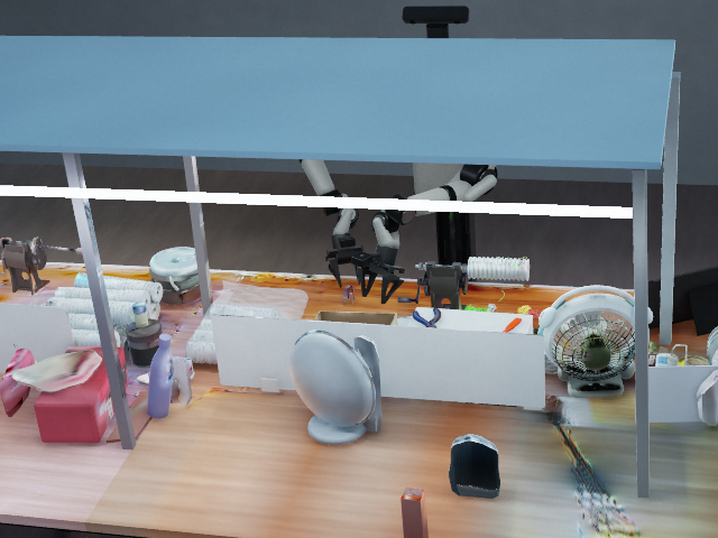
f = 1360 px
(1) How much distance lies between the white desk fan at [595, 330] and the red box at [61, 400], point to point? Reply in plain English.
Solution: They're about 126cm apart.
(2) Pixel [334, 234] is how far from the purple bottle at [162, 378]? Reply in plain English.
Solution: I'd say 77cm.
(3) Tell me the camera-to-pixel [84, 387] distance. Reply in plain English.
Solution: It's roughly 322cm from the lens.
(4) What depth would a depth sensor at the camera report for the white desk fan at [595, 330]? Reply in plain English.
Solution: Around 318cm.
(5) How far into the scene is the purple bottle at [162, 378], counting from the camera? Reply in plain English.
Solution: Around 321cm.
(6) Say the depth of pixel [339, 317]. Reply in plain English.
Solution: I'd estimate 333cm.
